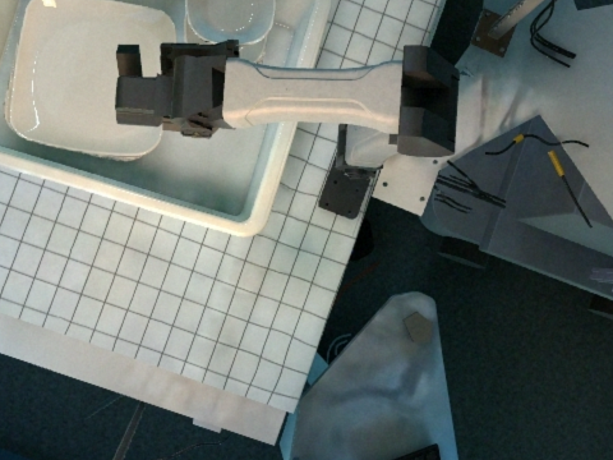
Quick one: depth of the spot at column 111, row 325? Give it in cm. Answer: 101.2cm or so.
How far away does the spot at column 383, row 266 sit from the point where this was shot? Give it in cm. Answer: I'd estimate 183.9cm.
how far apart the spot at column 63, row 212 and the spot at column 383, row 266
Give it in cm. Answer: ~105.1cm
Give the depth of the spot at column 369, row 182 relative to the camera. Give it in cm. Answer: Roughly 106.1cm.
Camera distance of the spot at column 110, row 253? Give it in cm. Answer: Depth: 101.5cm.
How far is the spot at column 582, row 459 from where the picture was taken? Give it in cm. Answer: 190.3cm from the camera.
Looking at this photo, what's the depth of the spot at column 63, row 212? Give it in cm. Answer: That's 100.6cm.
